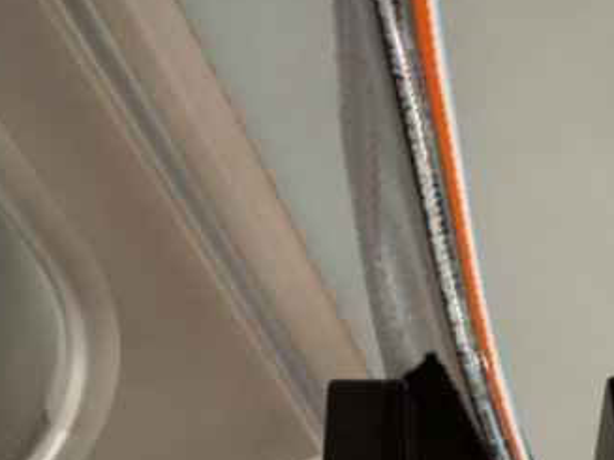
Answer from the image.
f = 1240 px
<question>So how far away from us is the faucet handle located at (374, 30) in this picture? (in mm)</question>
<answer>82 millimetres.</answer>
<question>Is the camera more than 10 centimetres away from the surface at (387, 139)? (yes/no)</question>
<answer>No.</answer>
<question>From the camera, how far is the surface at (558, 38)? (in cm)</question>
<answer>17.2 centimetres.</answer>
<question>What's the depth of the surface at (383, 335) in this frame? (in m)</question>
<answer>0.100 metres.</answer>
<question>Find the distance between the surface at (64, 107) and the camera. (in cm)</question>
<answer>15.7 centimetres.</answer>
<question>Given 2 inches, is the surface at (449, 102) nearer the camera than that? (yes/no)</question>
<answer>No.</answer>
